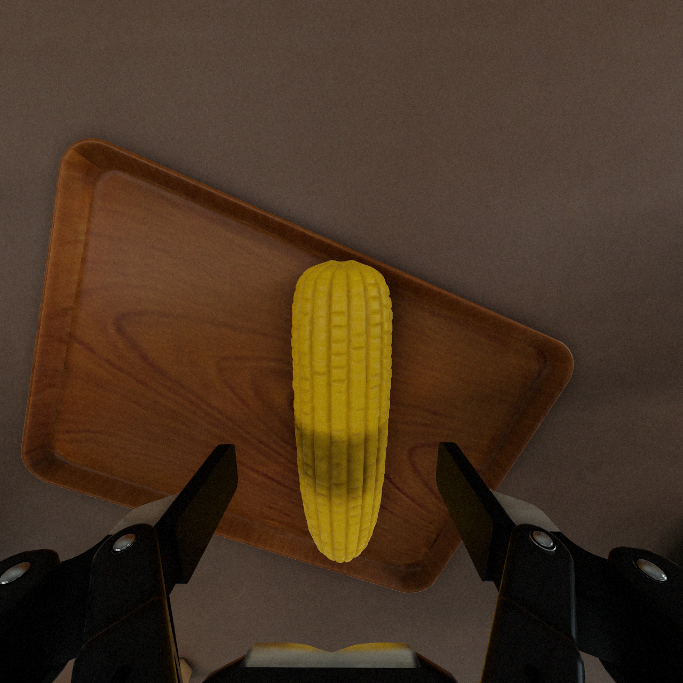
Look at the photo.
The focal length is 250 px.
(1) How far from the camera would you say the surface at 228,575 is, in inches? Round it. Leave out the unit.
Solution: 8
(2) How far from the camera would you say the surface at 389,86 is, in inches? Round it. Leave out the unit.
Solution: 5
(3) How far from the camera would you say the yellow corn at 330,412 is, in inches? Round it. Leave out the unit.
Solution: 4
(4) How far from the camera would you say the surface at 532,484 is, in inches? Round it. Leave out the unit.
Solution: 7
